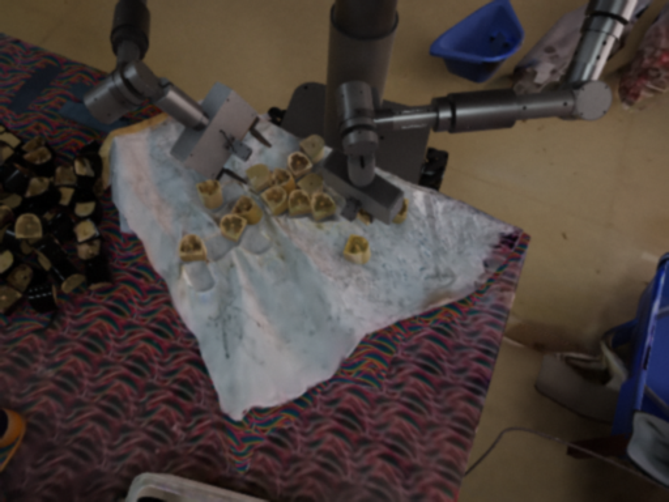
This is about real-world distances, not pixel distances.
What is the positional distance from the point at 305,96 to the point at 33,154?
3.069 feet

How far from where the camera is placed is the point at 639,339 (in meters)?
1.529

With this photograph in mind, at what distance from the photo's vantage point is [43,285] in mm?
980

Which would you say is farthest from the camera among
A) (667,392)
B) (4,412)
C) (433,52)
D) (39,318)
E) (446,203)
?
(433,52)

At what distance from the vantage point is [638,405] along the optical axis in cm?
134.3

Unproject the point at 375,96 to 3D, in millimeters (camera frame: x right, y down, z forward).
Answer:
(62, -232, 772)

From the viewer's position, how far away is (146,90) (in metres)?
0.740

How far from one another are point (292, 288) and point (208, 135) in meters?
0.349

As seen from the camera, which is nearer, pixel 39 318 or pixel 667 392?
pixel 39 318

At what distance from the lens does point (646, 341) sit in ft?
4.666

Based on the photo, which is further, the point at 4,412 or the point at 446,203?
the point at 446,203

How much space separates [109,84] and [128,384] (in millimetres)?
539

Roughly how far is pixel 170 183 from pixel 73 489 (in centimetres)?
61.2

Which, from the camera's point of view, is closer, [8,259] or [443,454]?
[443,454]

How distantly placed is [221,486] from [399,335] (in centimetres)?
42.5

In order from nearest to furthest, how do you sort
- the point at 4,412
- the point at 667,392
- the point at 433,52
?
the point at 4,412 < the point at 667,392 < the point at 433,52

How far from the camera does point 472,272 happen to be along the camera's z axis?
1079 mm

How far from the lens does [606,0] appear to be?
773mm

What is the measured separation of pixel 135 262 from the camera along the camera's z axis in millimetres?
1056

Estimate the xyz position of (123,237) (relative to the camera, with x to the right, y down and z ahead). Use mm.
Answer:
(-442, -29, 1078)

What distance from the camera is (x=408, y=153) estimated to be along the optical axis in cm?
169.4

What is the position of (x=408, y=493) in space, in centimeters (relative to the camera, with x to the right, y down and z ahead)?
(13.0, 42.6, 90.5)

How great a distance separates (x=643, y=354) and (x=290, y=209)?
1.058m
